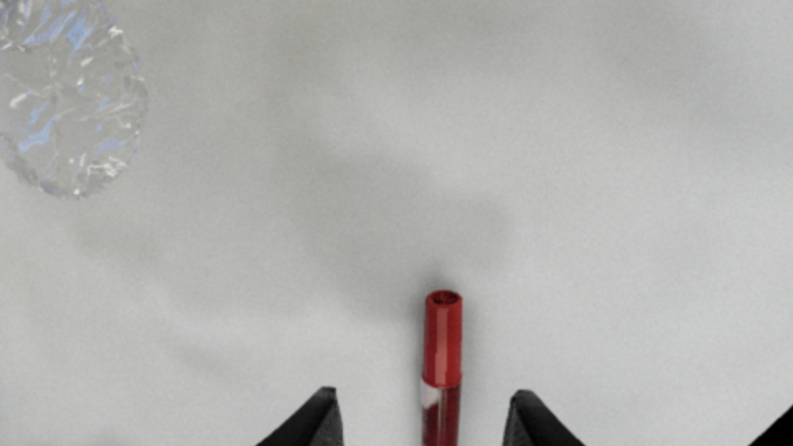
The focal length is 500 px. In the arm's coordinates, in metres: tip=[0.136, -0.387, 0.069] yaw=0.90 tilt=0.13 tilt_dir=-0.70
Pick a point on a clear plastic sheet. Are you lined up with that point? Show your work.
Clear plastic sheet: pixel (35, 77)
Where the gripper would land: (429, 321)
Gap right in the image ≈ -0.129 m
Gap up in the image ≈ 0.085 m
Image right, in the arm's axes = (cos(yaw), sin(yaw)) = (cos(0.90), sin(0.90)) = (0.622, 0.783)
Image up, in the arm's axes = (-sin(yaw), cos(yaw)) = (-0.783, 0.622)
Move = gap right × image right + gap up × image up = -0.129 × (0.622, 0.783) + 0.085 × (-0.783, 0.622) = (-0.147, -0.048) m
New position = tip + move = (0.136, -0.387) + (-0.147, -0.048) = (-0.011, -0.435) m
Length of the move = √((-0.147)² + (-0.048)²) = 0.155 m
Lined up (within 0.02 m)? 0.155 ≥ 0.02, so no
